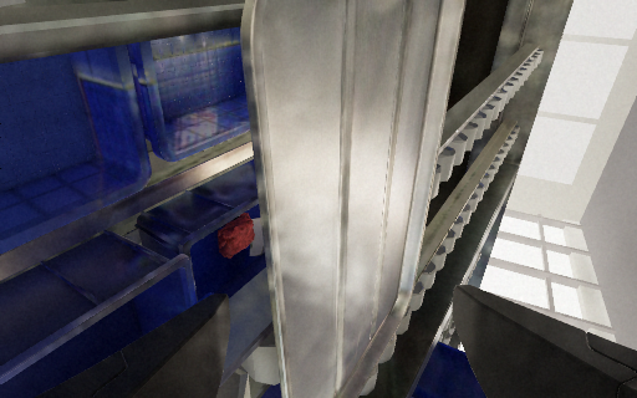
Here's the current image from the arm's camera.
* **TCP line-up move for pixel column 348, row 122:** right by 1cm, up by 5cm
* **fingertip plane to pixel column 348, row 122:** 5cm
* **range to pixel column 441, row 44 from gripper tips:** 15cm
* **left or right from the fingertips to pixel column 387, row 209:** right
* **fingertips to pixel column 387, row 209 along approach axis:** 11cm
